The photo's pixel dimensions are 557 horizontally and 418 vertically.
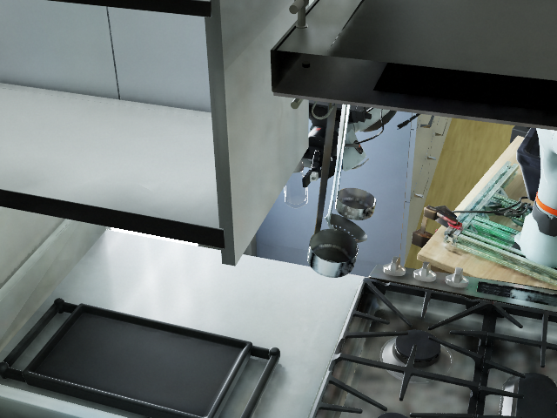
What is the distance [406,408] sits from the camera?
152.9cm

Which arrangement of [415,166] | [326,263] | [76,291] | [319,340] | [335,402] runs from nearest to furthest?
[326,263] < [335,402] < [319,340] < [76,291] < [415,166]

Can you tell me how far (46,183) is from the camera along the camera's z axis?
1.111 metres

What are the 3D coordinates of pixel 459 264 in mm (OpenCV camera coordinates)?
(469, 144, 2090)

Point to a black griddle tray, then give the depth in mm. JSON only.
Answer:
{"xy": [100, 355], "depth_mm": 1585}

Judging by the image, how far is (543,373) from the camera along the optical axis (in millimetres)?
1601

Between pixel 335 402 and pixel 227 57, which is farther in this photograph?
pixel 335 402

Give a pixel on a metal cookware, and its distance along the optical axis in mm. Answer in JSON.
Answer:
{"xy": [341, 254], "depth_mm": 1255}

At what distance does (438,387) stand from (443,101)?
866 millimetres

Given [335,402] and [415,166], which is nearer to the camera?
[335,402]

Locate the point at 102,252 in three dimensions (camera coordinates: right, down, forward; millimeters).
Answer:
(-418, 102, 1911)

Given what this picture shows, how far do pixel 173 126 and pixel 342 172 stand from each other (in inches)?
70.12

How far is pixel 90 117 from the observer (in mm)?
1274

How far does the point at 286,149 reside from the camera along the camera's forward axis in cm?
118.2

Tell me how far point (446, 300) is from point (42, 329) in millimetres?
844

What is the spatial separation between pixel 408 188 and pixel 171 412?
5.530ft

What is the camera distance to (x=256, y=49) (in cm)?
98.4

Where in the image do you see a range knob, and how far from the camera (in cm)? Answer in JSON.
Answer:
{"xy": [426, 271], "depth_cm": 176.2}

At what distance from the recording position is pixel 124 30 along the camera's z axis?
49.90 inches

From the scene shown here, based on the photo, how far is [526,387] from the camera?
5.050 feet
